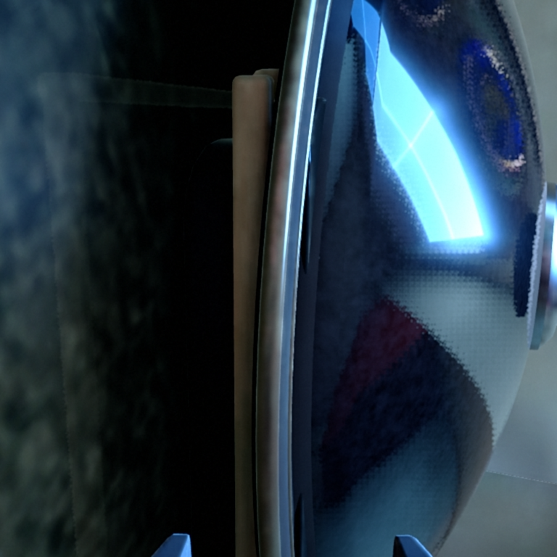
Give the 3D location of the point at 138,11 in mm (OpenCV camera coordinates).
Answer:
(-29, -55, 132)

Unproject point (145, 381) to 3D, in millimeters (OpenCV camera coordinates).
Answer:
(-31, 24, 148)

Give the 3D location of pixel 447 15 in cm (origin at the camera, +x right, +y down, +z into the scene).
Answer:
(4.4, -6.9, 16.7)

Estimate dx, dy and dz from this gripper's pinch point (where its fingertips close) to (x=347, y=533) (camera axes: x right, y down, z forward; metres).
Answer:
(0.016, 0.018, 0.058)

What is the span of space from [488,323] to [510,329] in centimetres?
2.1

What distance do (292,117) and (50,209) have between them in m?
0.046

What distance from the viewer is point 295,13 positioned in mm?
117

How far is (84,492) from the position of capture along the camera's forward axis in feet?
0.425

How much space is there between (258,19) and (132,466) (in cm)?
13.1

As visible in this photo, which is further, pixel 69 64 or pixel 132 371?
pixel 132 371

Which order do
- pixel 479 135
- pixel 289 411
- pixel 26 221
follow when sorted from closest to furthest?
pixel 26 221
pixel 289 411
pixel 479 135

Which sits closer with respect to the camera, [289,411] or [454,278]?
[289,411]

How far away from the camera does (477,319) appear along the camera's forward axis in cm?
18.0

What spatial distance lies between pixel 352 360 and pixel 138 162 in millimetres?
65

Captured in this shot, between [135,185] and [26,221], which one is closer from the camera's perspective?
[26,221]

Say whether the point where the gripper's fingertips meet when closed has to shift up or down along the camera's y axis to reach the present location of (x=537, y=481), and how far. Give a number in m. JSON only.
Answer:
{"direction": "down", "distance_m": 0.138}

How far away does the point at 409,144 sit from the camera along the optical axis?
151mm

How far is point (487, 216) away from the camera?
0.178 m

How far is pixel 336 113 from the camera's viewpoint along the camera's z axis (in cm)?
13.9

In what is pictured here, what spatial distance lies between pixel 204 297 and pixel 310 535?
0.210ft

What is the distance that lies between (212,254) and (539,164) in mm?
132

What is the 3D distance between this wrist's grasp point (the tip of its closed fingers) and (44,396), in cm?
5.2

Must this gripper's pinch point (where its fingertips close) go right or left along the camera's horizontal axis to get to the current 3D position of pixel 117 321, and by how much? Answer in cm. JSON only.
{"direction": "left", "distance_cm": 3.6}

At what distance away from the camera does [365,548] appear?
17.2 centimetres

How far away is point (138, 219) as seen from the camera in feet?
0.457

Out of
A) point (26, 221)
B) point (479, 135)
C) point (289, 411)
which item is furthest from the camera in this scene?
point (479, 135)

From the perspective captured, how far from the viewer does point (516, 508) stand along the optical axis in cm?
62.2
